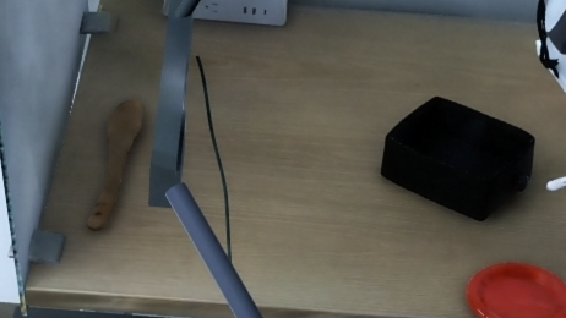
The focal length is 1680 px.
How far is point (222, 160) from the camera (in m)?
2.30
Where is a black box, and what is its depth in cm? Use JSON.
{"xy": [467, 163], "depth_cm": 230.6}
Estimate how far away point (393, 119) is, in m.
2.40
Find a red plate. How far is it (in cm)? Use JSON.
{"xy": [513, 306], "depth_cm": 207.9}
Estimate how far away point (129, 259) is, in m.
2.12
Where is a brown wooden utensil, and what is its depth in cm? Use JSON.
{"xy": [119, 125], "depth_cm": 233.0}
